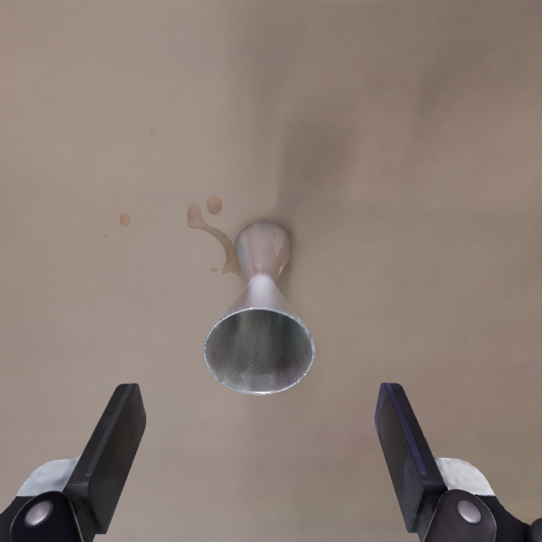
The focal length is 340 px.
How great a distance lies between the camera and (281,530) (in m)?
0.42

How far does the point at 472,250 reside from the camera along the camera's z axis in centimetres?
25.2

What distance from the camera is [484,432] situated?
0.34 meters

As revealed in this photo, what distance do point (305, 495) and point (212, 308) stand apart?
265 mm

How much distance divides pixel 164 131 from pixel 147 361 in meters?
0.19

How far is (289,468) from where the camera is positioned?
0.36 meters

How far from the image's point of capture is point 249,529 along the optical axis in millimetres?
416

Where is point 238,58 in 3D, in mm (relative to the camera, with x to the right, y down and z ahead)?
(-18, -122, 197)

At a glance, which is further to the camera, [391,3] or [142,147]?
[142,147]

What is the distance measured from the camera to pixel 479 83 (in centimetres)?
20.4

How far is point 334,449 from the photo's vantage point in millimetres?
351

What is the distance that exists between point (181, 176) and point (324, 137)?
96mm

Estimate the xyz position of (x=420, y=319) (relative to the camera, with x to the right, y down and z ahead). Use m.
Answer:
(0.123, 0.039, 0.280)

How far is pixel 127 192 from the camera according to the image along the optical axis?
23.1 centimetres

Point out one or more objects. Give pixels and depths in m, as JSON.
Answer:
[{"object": "silver metal jigger", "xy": [261, 342], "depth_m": 0.178}]

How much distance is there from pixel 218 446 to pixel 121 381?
0.12 metres

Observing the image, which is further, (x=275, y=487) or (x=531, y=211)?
(x=275, y=487)

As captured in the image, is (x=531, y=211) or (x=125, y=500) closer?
(x=531, y=211)
